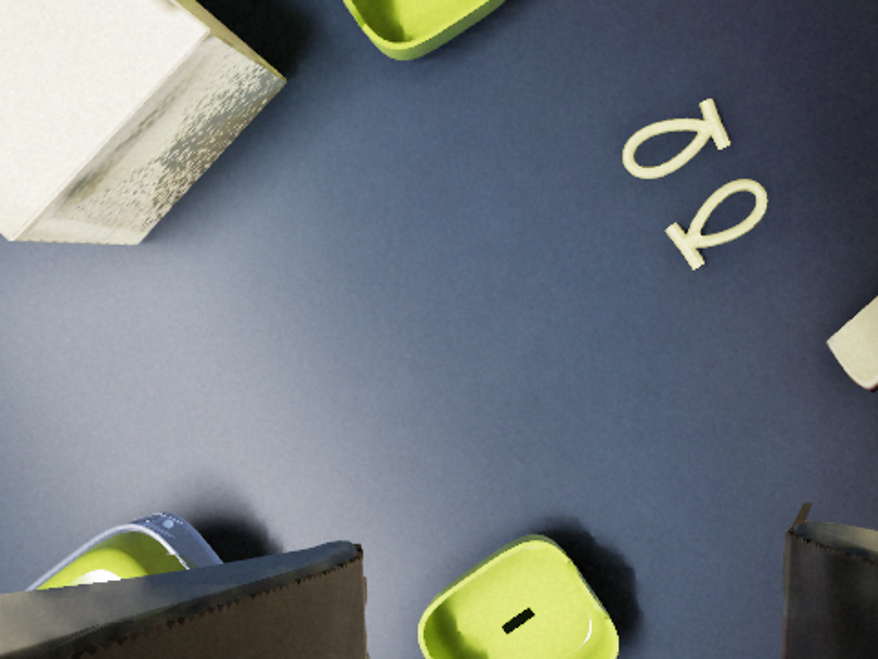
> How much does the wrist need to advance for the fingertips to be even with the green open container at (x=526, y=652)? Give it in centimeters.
19.8 cm
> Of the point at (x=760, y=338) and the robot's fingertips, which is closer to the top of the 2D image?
the point at (x=760, y=338)
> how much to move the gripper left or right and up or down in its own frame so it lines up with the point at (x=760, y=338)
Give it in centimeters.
right 5.2 cm / down 3.8 cm
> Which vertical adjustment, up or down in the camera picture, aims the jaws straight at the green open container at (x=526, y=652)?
down
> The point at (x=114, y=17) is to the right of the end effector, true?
no
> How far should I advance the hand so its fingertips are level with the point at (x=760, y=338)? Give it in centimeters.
22.6 cm
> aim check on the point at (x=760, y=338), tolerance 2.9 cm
no
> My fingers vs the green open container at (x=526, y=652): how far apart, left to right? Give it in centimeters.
left 1.4 cm
